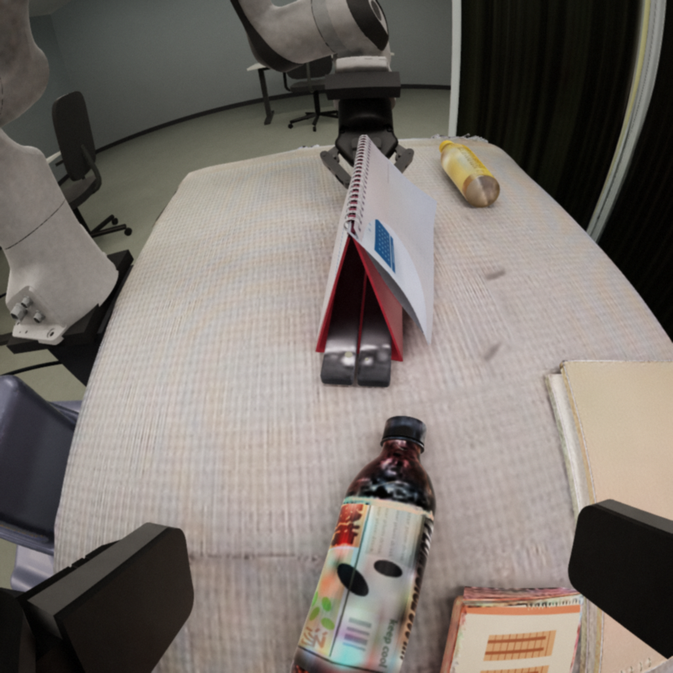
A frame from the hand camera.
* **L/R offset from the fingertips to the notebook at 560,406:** 18 cm to the right
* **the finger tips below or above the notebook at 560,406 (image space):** Below
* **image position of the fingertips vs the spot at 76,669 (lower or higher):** Higher
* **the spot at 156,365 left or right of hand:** Left
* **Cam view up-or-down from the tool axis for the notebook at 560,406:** Up
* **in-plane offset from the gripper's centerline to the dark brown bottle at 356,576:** 0 cm to the left and 6 cm down
